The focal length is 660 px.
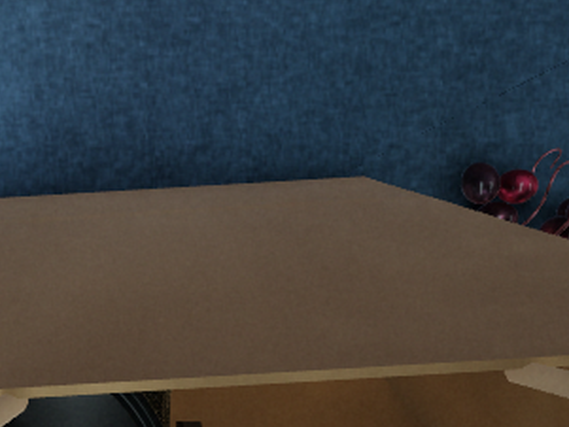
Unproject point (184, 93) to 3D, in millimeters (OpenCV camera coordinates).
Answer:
(-53, -64, 345)

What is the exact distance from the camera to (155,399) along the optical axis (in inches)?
6.99

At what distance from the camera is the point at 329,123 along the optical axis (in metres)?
0.361

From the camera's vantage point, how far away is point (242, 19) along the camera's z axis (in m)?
0.345

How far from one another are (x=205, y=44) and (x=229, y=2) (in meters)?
0.025

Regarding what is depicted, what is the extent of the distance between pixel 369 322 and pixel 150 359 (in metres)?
0.040

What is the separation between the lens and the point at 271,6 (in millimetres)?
347

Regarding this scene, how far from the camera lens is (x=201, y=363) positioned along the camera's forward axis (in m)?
0.099

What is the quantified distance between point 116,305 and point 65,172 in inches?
8.98

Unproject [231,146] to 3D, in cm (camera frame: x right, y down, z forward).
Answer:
(-2.9, -3.6, 35.3)

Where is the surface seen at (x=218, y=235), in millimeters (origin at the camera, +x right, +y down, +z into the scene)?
(-21, 7, 207)

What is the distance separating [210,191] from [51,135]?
9.2 cm

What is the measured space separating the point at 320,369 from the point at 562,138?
32.6 centimetres

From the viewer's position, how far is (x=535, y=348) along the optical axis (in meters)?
0.106

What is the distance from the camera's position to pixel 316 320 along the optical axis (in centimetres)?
12.0

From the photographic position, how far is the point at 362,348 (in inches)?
4.15

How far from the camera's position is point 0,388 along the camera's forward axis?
89 millimetres

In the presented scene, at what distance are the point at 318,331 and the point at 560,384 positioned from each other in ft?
0.117
